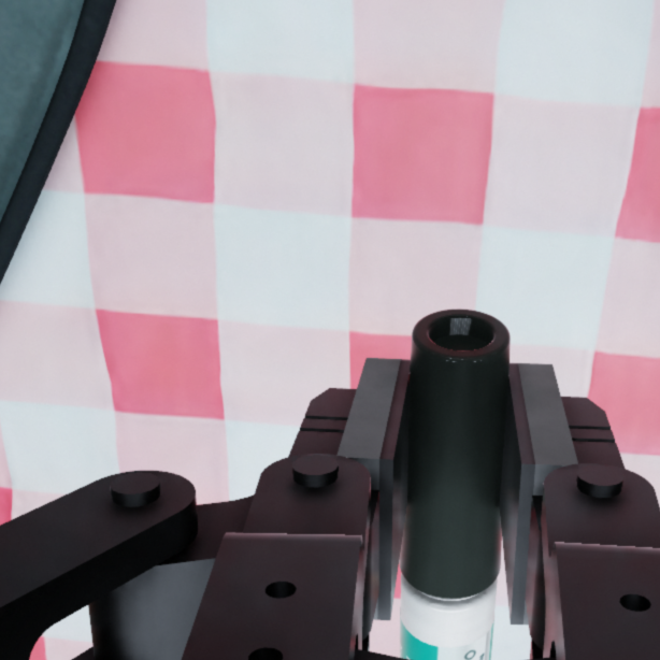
distance the point at (463, 89) and the point at (529, 642)
[meters] No need to be exact. Just the number. 0.23
The point at (463, 89) is how far from the camera (meters)? No need to be exact. Just the number. 0.30
Would you say the point at (248, 96) is behind the point at (486, 325), depth-wise, from the camera's view? yes
From this vantage point, how far off is the point at (212, 427) (meters)? No need to be exact. Just the number. 0.38
In terms of distance to the camera, which is greater: the point at (382, 404) or the point at (529, 642)? point at (529, 642)
